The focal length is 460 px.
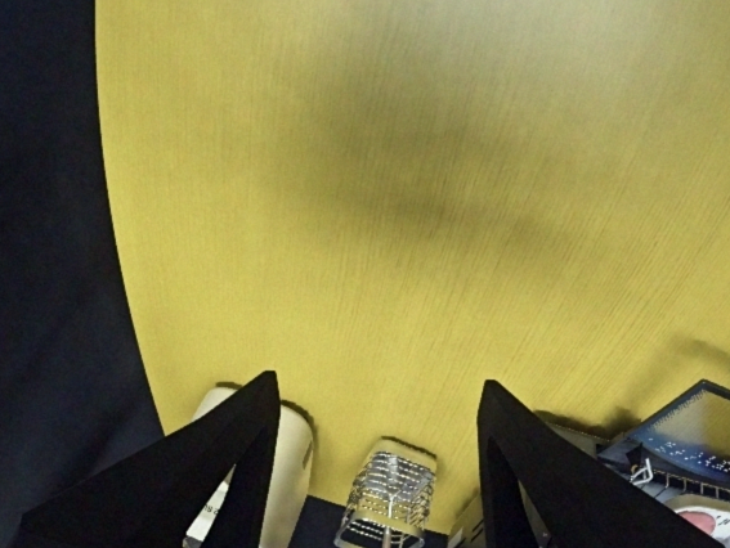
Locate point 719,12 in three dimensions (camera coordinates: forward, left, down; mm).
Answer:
(185, -200, -165)

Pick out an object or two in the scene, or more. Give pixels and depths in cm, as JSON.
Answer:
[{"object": "silver wire basket", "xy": [428, 465], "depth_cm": 44.6}]

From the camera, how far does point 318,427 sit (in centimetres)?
48.7

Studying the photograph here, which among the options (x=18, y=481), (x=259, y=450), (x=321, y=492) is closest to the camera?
(x=259, y=450)

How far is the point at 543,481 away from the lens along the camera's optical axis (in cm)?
6.6

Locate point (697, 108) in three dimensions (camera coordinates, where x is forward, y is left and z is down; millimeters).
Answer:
(221, -200, -111)

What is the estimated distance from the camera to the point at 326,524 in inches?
28.04

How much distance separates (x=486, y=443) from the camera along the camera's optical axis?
0.104 m

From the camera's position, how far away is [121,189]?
369 mm

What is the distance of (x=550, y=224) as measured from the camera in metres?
0.295

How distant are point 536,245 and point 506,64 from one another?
12.5cm

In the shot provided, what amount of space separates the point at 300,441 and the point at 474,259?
261 mm

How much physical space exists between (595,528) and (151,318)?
1.584ft

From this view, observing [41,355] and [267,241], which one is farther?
[41,355]

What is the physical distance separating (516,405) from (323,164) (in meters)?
0.253

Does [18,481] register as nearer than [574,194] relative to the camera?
No

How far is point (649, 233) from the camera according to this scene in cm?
27.5

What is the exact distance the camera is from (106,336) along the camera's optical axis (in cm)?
95.1
